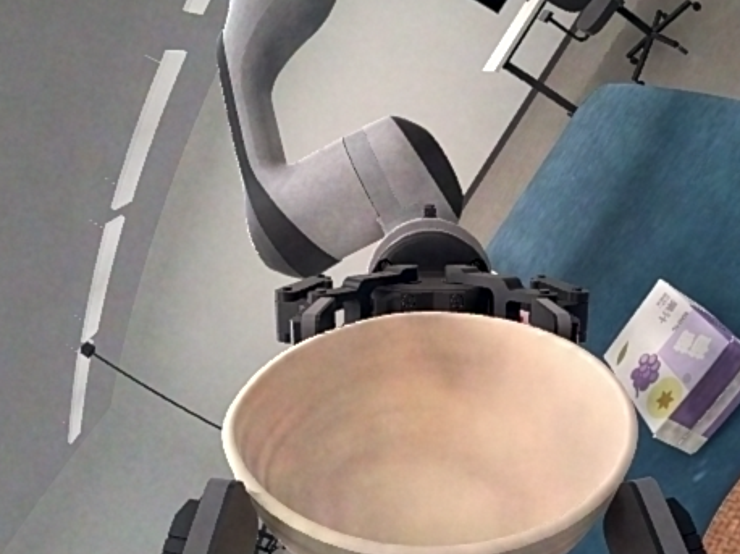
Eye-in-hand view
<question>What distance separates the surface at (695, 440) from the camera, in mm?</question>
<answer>~217 mm</answer>
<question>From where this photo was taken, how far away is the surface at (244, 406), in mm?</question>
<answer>~139 mm</answer>
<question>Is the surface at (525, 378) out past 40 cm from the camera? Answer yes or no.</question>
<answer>no</answer>
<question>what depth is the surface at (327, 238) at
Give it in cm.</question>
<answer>~39.6 cm</answer>
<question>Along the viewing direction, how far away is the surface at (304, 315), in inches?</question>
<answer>~7.1 in</answer>
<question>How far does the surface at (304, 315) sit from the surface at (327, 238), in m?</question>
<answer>~0.221 m</answer>
